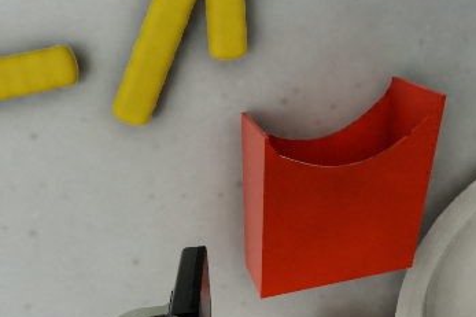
**Question:** How far does the hand need to go straight ahead to be even with the yellow toy fry at (231,24)?
(A) 250 mm
(B) 149 mm
(C) 53 mm
(D) 89 mm
**Answer:** C

**Question:** If I wanted my jaws lined up with the yellow toy fry at (231,24), how far would I slide sideways?
(A) left 36 mm
(B) right 36 mm
**Answer:** A

**Question:** how far forward must the claw go to be level with the point at (24,148)
(A) 79 mm
(B) 27 mm
(C) 46 mm
(D) 136 mm
**Answer:** C

**Question:** Say whether the point at (24,148) is left of the gripper.
(A) No
(B) Yes
**Answer:** B

**Question:** Relative to the claw's center line in the wrist camera, how far up or down is the yellow toy fry at (231,24)?
(A) up 61 mm
(B) down 61 mm
**Answer:** A

